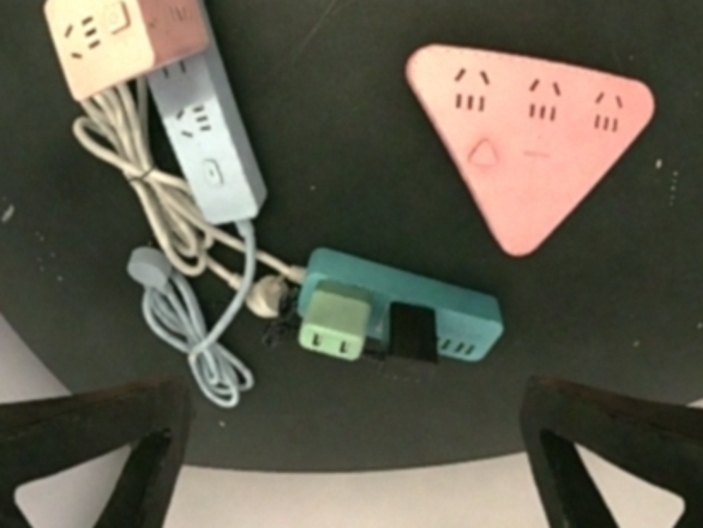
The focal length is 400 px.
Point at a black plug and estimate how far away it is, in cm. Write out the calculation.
Location: (417, 342)
Edge pixels: (396, 378), (412, 305)
Apparent size = √((412 − 396)² + (378 − 305)²) = 75 px
Physical size ≈ 5.3 cm
Depth = focal length × physical size ÷ apparent size = 400 × 5.3 ÷ 75 = 28.3 cm
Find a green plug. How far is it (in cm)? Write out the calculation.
Location: (342, 335)
Edge pixels: (307, 311), (366, 327)
Apparent size = √((366 − 307)² + (327 − 311)²) = 61 px
Physical size ≈ 4.0 cm
Depth = focal length × physical size ÷ apparent size = 400 × 4.0 ÷ 61 = 26.2 cm
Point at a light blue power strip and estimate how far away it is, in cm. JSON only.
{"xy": [239, 182], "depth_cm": 25.1}
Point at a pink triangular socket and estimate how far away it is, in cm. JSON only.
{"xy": [518, 108], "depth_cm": 20.2}
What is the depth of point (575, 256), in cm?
29.2
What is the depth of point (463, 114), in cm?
20.7
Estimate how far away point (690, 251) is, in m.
0.277
